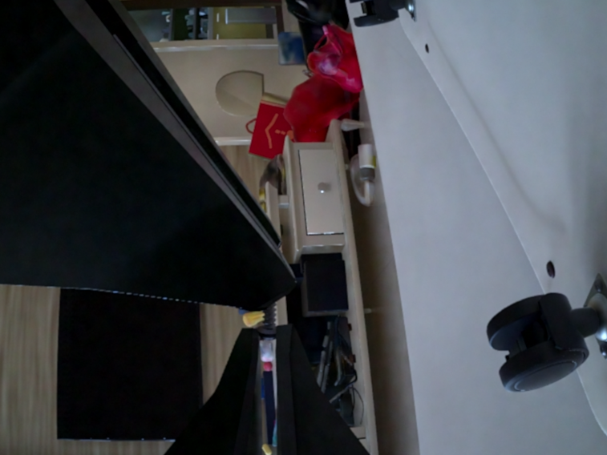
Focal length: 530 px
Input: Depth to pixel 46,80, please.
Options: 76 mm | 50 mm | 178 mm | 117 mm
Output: 76 mm
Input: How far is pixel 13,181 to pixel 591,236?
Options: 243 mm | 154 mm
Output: 243 mm
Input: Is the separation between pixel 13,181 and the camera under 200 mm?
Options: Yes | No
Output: Yes
